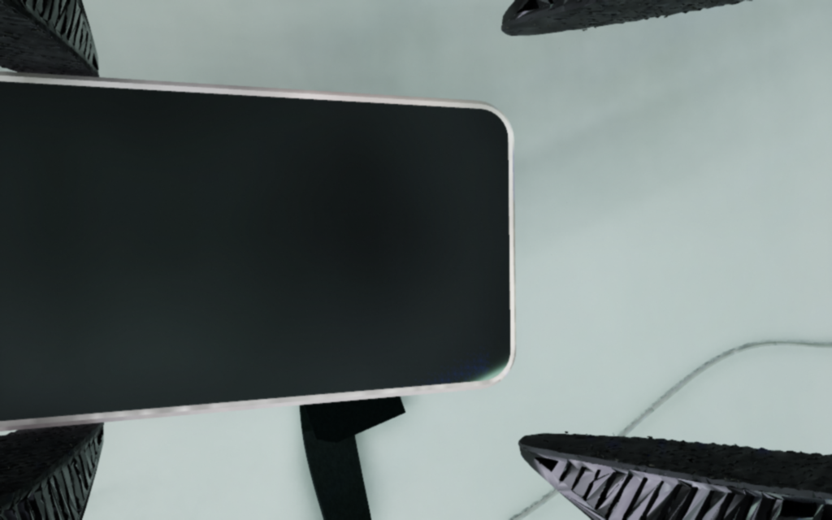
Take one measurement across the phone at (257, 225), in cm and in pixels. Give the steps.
Actual size ≈ 7.5 cm
Opposite edges: (257, 87), (257, 408)
Size in pixels = 408 − 87 = 321 px
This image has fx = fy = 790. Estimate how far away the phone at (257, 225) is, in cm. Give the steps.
Distance = focal length × actual size / size in pixels = 790 × 7.5 / 321 = 18.5 cm
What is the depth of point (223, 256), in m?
0.18
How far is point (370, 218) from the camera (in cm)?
19.6
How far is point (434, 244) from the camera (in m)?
0.20
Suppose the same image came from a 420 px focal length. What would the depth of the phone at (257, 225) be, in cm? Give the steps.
Distance = focal length × actual size / size in pixels = 420 × 7.5 / 321 = 9.8 cm
